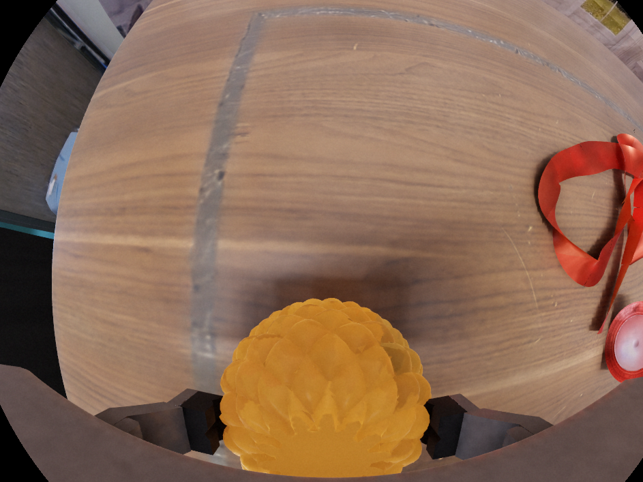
Along the gripper's pointing direction, the red ribbon seen at (612,153) lies ahead of the fingertips by 61 millimeters.
In this image, the red ribbon seen at (612,153) sits on the gripper's right.
